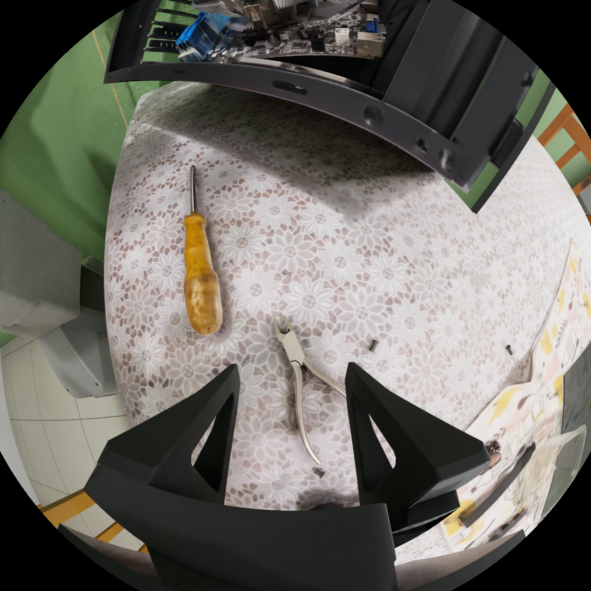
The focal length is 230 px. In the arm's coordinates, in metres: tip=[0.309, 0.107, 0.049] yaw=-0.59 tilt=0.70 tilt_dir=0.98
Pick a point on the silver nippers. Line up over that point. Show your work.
Silver nippers: at (298, 361)
Going straight down, the gripper lands at: (292, 368)
Offset right in the picture ~ 0.005 m
Offset up in the picture ~ 0.006 m
Picture right, in the arm's axes = (cos(yaw), sin(yaw)) = (cos(-0.59), sin(-0.59)) = (0.831, -0.556)
Picture up, in the arm's axes = (-sin(yaw), cos(yaw)) = (0.556, 0.831)
Move = offset right * picture right + offset up * picture up = 0.005 * (0.831, -0.556) + 0.006 * (0.556, 0.831) = (0.007, 0.002) m
New position = tip + move = (0.309, 0.107) + (0.007, 0.002) = (0.316, 0.109) m
Length of the move = sqrt(0.007**2 + 0.002**2) = 0.007 m
Lined up before moving (within 0.02 m)? 0.007 < 0.02, so yes
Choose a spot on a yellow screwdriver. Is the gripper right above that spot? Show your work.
Yellow screwdriver: at (209, 315)
Going straight down, the gripper lands at: (292, 368)
Offset right in the picture ~ -0.050 m
Offset up in the picture ~ 0.032 m
Picture right, in the arm's axes = (cos(yaw), sin(yaw)) = (cos(-0.59), sin(-0.59)) = (0.831, -0.556)
Picture up, in the arm's axes = (-sin(yaw), cos(yaw)) = (0.556, 0.831)
Move = offset right * picture right + offset up * picture up = -0.050 * (0.831, -0.556) + 0.032 * (0.556, 0.831) = (-0.024, 0.054) m
New position = tip + move = (0.309, 0.107) + (-0.024, 0.054) = (0.285, 0.161) m
Length of the move = sqrt((-0.024)**2 + 0.054**2) = 0.059 m
Lined up (within 0.02 m)? 0.059 >= 0.02, so no
